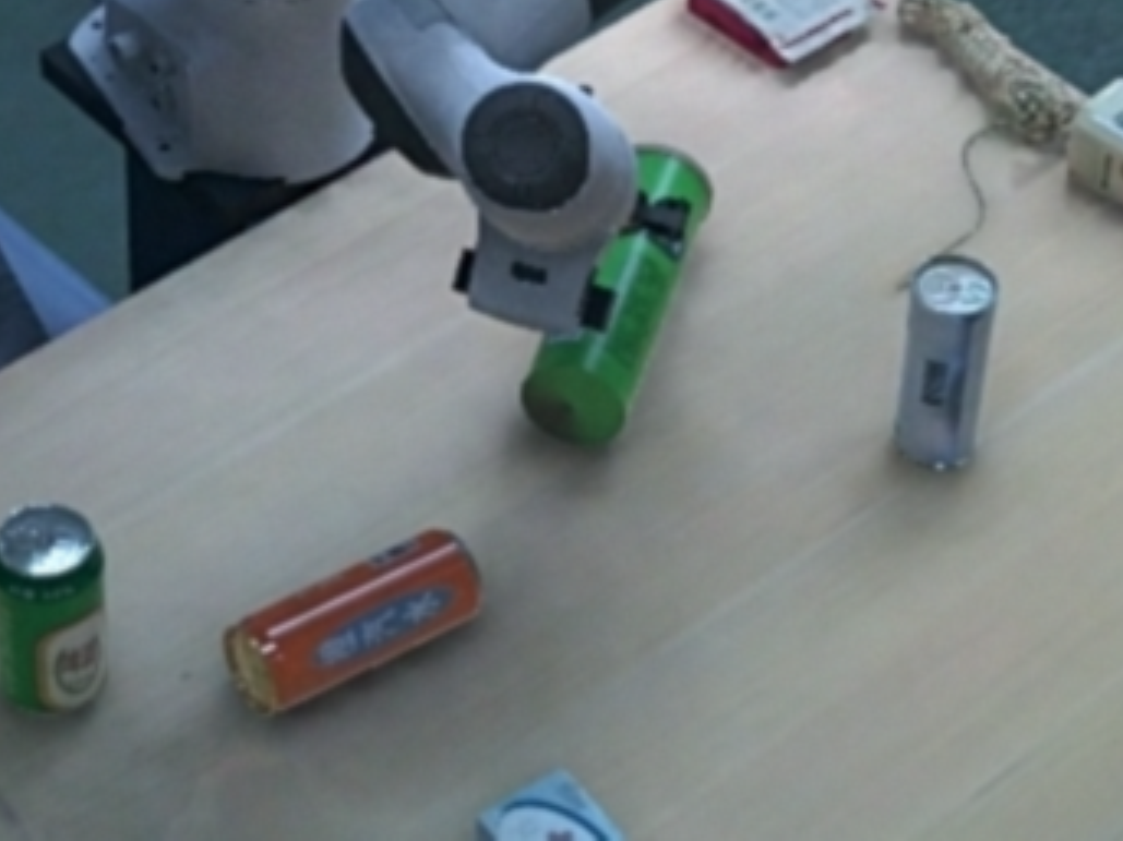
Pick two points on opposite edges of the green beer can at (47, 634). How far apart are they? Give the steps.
Actual size ≈ 12.1 cm
Edge pixels: (47, 504), (47, 713)
Size in pixels = 713 - 504 = 209 px
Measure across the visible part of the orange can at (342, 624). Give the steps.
Actual size ≈ 15.4 cm
Edge pixels: (232, 679), (474, 559)
Size in pixels = sqrt((474 - 232)^2 + (679 - 559)^2) = 270 px
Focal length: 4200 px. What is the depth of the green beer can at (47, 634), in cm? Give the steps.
Distance = focal length * actual size / size in pixels = 4200 * 12.1 / 209 = 243.2 cm
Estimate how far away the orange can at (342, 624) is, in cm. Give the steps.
Distance = focal length * actual size / size in pixels = 4200 * 15.4 / 270 = 239.6 cm
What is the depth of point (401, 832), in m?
2.327
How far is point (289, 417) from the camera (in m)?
2.578
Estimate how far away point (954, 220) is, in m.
2.740
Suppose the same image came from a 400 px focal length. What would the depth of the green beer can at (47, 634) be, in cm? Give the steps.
Distance = focal length * actual size / size in pixels = 400 * 12.1 / 209 = 23.2 cm
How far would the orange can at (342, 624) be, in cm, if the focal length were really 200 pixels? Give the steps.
Distance = focal length * actual size / size in pixels = 200 * 15.4 / 270 = 11.4 cm
